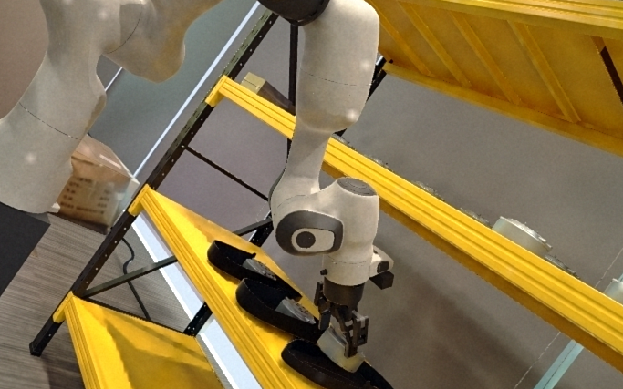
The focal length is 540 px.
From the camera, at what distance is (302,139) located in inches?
36.23

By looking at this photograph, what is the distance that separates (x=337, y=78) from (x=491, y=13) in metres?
0.462

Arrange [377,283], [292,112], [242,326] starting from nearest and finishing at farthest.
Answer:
[377,283] → [242,326] → [292,112]

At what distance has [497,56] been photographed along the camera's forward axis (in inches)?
52.13

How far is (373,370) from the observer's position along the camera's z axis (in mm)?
1210

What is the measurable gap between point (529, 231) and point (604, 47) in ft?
1.295

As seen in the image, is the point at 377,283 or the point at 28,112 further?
the point at 377,283

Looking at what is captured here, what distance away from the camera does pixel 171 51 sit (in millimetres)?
903

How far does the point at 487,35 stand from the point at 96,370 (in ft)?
4.169

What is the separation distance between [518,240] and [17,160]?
80.1 cm

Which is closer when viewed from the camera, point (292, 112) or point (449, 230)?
point (449, 230)

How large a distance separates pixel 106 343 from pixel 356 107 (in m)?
1.122

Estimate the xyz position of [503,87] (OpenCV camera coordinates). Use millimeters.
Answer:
(510, -285, 1429)

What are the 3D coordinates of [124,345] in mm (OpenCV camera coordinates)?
(-551, 447, 1580)

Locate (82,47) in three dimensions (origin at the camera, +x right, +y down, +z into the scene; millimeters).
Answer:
(-348, -223, 828)

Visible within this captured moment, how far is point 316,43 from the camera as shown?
761mm

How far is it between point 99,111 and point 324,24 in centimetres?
41.4

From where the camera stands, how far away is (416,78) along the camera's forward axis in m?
1.772

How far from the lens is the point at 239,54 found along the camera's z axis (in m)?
1.646

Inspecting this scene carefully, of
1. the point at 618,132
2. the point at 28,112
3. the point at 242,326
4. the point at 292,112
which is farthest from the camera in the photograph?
the point at 292,112

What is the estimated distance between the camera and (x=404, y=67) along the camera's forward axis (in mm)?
1835

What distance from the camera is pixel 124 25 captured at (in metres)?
0.848

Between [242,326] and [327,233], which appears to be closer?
[327,233]
